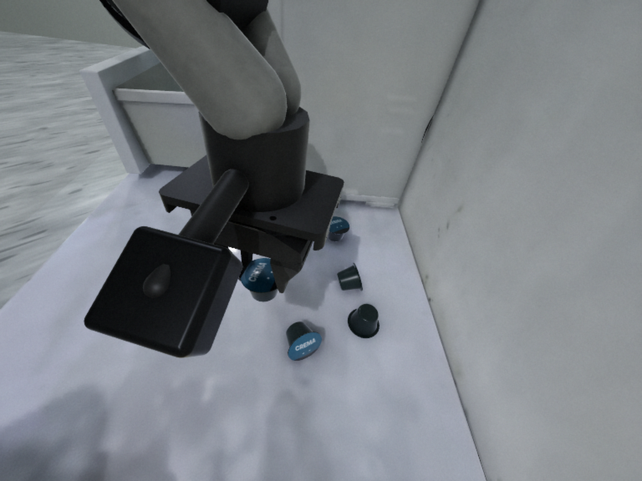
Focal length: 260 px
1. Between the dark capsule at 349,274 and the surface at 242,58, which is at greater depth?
dark capsule at 349,274
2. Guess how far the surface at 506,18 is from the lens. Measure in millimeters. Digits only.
249
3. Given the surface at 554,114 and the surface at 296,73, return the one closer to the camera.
surface at 296,73
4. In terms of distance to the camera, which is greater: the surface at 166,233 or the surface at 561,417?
surface at 561,417
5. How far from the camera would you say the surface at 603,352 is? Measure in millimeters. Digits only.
151
